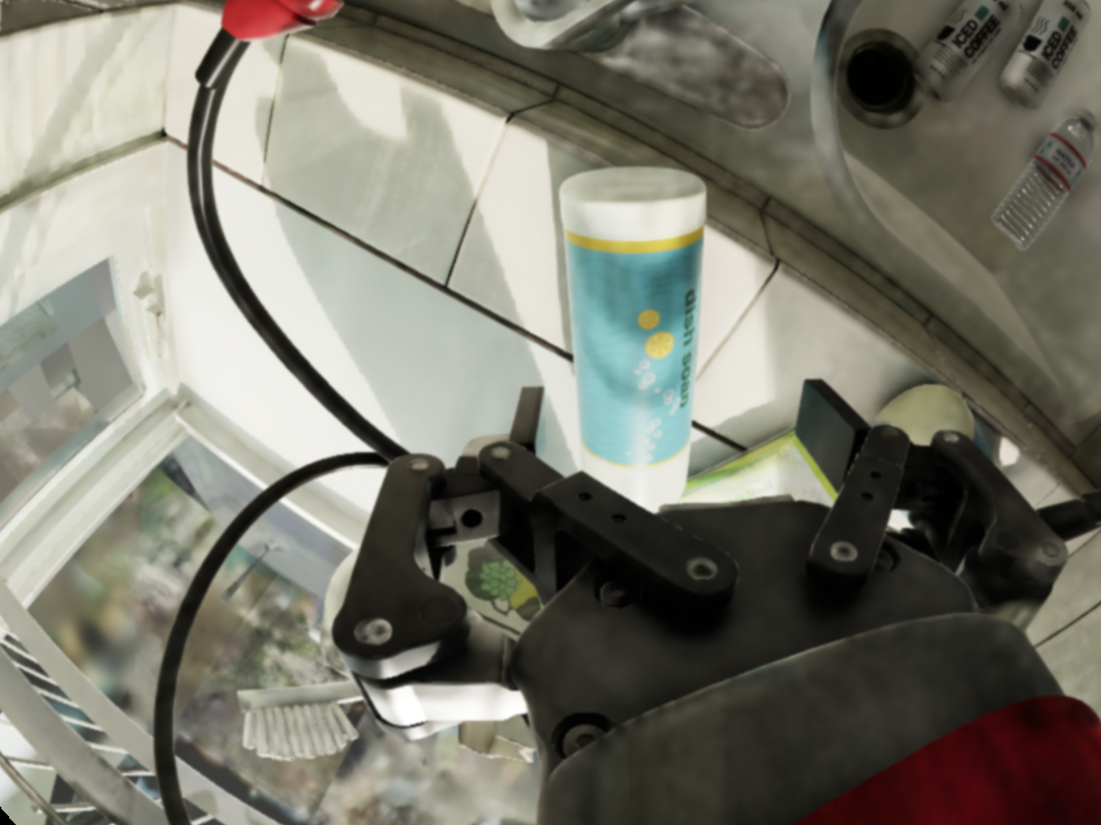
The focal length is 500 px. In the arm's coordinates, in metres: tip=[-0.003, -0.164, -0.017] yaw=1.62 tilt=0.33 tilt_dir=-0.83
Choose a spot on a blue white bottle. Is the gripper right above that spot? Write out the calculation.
Blue white bottle: pixel (619, 284)
Where the gripper would land: (677, 331)
Offset right in the image ≈ -0.024 m
Offset up in the image ≈ 0.022 m
Image right, in the arm's axes = (cos(yaw), sin(yaw)) = (cos(1.62), sin(1.62)) = (-0.049, 0.999)
Image up, in the arm's axes = (-sin(yaw), cos(yaw)) = (-0.999, -0.049)
Move = offset right · image right + offset up · image up = -0.024 · (-0.049, 0.999) + 0.022 · (-0.999, -0.049) = (-0.021, -0.025) m
New position = tip + move = (-0.003, -0.164) + (-0.021, -0.025) = (-0.024, -0.189) m
Length of the move = √((-0.021)² + (-0.025)²) = 0.033 m
Lined up (within 0.02 m)? 0.033 ≥ 0.02, so no
